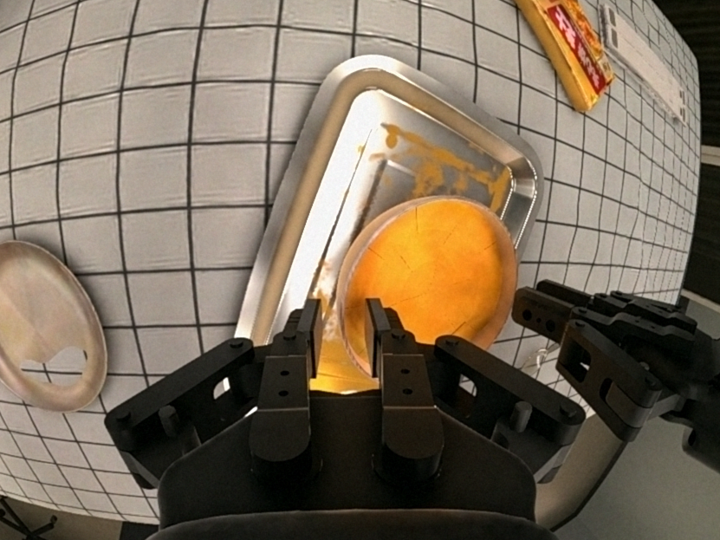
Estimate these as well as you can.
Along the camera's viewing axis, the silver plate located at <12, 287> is 14.0 centimeters out.
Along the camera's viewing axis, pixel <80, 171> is 14.4 centimeters out.
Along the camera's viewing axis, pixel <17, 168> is 12.4 centimeters out.
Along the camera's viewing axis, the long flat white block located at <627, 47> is 22.9 centimeters out.
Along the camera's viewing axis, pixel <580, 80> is 21.2 centimeters out.
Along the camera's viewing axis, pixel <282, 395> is 7.5 centimeters out.
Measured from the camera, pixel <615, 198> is 29.1 centimeters away.
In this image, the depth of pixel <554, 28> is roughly 19.1 centimeters.
